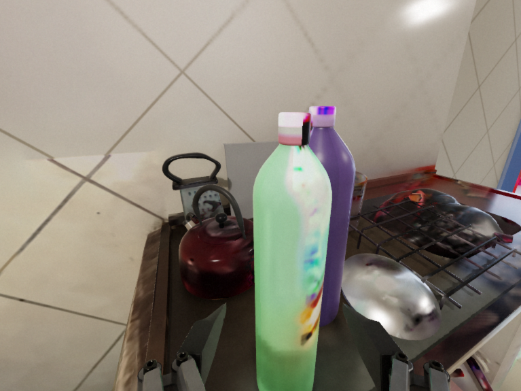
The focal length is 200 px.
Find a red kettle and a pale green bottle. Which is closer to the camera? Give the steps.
Red kettle: pixel (217, 266), depth ~ 35.0 cm
Pale green bottle: pixel (291, 326), depth ~ 18.9 cm
Depths: 18.9 < 35.0
Closer: pale green bottle
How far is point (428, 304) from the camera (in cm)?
33.2
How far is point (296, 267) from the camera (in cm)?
17.1
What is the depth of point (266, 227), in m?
0.17
